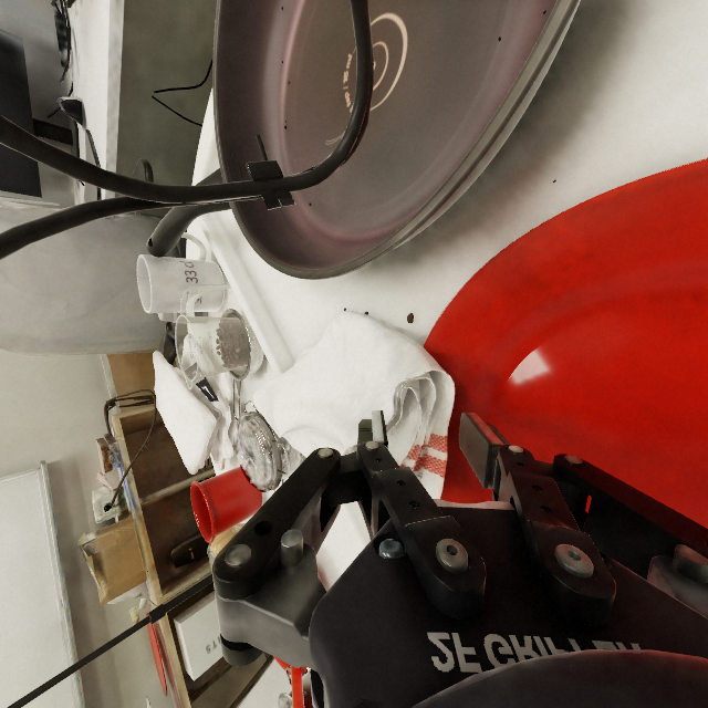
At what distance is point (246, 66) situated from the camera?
0.913 feet

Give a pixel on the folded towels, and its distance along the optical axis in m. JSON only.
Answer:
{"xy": [184, 408], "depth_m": 0.464}

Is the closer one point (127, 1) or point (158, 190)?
point (158, 190)

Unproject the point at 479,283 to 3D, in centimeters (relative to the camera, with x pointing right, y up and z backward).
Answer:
(7.1, 4.0, -16.4)

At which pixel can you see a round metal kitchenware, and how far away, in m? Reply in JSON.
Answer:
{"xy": [258, 472], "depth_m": 0.338}

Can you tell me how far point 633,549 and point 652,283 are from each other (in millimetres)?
110

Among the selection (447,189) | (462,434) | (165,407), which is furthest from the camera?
(165,407)

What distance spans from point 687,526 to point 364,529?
0.23 meters

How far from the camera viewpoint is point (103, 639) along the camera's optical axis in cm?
108.0

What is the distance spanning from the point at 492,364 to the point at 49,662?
173.4 cm

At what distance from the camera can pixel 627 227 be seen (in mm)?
122

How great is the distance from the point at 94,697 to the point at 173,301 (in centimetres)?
155.2

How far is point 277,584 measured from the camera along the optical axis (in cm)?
6.9

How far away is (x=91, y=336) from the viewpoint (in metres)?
1.05

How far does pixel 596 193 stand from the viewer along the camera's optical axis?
142 millimetres

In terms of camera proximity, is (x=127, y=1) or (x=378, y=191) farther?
(x=127, y=1)

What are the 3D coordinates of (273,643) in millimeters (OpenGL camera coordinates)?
(-18, -64, -64)

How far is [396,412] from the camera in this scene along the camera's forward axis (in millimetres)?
179

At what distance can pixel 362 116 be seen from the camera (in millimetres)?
98
